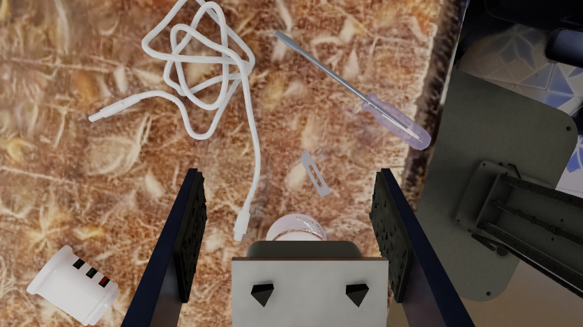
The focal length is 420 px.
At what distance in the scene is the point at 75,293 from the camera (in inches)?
12.91

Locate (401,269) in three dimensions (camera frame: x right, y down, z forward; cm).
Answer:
(3.7, 3.6, 14.6)

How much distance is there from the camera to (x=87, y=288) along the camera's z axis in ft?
1.081

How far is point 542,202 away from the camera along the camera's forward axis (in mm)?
892

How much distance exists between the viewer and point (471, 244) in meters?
1.079

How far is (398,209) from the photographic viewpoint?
0.516ft

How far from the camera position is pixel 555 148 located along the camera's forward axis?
1.052 m

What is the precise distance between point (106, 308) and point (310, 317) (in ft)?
1.036

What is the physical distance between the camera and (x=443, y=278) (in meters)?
0.127

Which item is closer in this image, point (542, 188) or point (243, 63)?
point (243, 63)

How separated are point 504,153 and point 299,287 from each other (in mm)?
1103

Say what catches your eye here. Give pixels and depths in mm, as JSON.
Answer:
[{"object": "white cable", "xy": [175, 56], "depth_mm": 293}, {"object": "clear handled screwdriver", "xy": [390, 114], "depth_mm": 333}, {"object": "flat grey slotted strip", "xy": [308, 161], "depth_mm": 351}]

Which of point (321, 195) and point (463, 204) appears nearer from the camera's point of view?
point (321, 195)

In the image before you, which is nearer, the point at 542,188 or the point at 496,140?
the point at 542,188

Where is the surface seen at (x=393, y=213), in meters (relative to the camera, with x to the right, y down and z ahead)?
(0.037, 0.018, 0.156)

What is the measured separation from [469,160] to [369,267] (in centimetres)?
106.0

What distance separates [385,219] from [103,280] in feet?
0.890

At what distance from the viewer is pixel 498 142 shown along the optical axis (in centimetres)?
104.4
